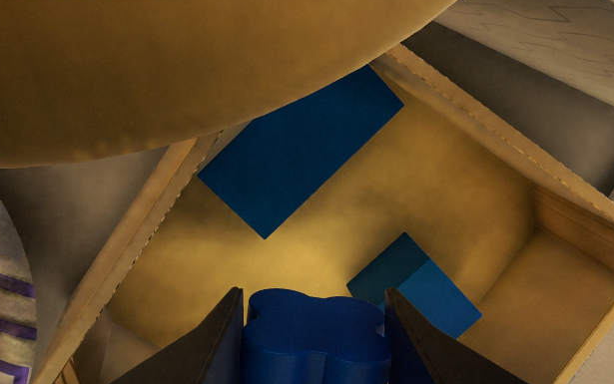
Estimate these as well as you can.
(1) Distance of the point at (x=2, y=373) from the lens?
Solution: approximately 20.4 cm
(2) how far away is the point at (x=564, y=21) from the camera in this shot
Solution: approximately 13.8 cm
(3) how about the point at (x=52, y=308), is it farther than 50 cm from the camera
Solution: no
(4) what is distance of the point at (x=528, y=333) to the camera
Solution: approximately 22.8 cm
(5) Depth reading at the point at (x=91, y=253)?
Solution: approximately 23.9 cm
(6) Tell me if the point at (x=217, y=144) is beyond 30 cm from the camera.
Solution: no
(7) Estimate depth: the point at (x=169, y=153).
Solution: approximately 21.9 cm
